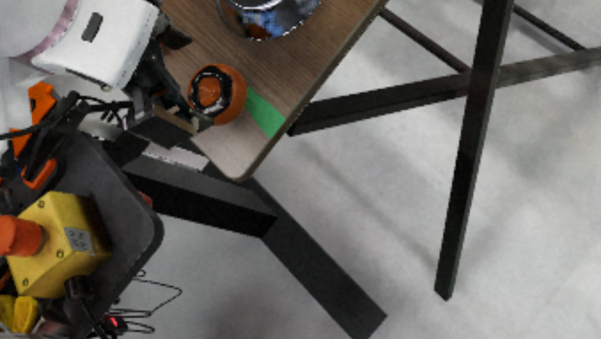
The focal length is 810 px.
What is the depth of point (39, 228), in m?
0.78
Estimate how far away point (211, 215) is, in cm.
132.6
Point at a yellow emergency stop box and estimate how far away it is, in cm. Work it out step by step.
Location: (48, 265)
Endpoints: (31, 206), (79, 299)
Size in pixels = sqrt((79 - 31)^2 + (299 - 206)^2) = 105 px
Physical size: about 10.3 cm
Distance from the camera = focal length * physical size / size in pixels = 810 * 10.3 / 105 = 79.5 cm
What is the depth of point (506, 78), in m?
1.07
